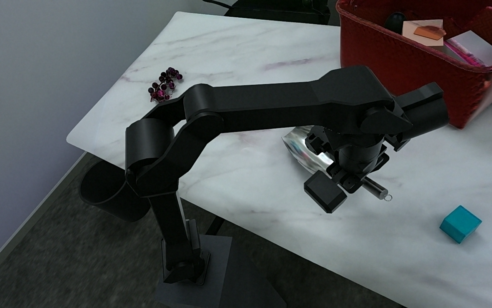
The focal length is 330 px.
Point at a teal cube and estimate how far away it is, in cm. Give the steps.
Location: (459, 226)
Opposite edges: (449, 236), (470, 212)
Apparent span = sqrt((470 - 449)^2 + (236 - 212)^2) = 32 px
Actual span ≈ 5.6 cm
Distance from the camera = focal length * actual span / apparent span = 330 * 5.6 / 32 = 57.7 cm
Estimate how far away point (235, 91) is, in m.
0.343
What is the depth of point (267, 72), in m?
0.939
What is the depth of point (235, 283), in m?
0.703
